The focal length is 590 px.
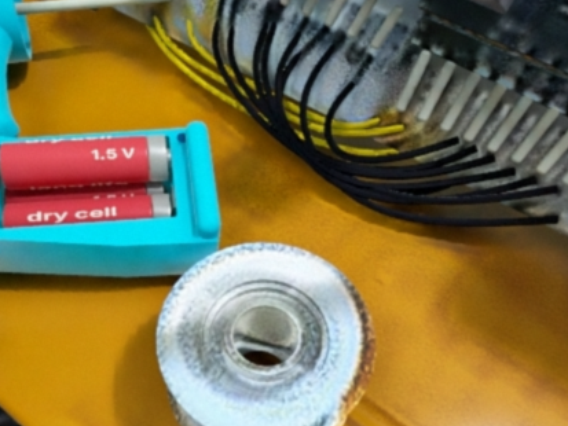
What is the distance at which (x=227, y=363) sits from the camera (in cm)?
14.6

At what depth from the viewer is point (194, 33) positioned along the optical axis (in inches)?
9.31

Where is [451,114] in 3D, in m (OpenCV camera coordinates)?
(0.050, -0.029, 0.193)

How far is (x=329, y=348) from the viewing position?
0.482 feet

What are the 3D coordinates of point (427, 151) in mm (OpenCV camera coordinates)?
(44, -18, 201)

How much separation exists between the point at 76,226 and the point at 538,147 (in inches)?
5.66

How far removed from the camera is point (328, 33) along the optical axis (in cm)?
21.7

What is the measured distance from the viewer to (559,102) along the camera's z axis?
7.12 inches

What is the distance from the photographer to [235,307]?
15.5 centimetres

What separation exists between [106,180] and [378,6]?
107 mm

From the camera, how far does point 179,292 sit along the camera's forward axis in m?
0.15

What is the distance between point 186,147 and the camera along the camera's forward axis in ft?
0.62

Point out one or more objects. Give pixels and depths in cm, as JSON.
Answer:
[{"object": "red battery", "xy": [129, 161], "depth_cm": 17.8}, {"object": "solder wire spool", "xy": [268, 279], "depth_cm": 15.7}]

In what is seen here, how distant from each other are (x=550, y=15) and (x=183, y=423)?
0.15 metres

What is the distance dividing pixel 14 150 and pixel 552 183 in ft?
0.54
